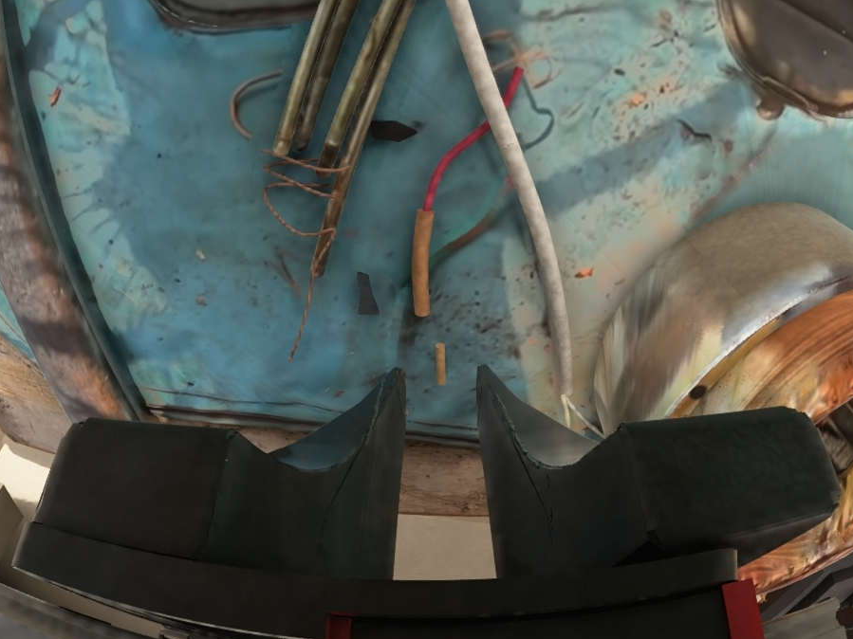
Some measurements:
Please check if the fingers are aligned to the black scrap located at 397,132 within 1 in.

No

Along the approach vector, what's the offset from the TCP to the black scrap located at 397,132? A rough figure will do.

Roughly 0.03 m.

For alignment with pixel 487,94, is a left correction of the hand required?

No

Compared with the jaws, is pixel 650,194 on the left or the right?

Right, judging by the image.

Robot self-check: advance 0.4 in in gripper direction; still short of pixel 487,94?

Yes

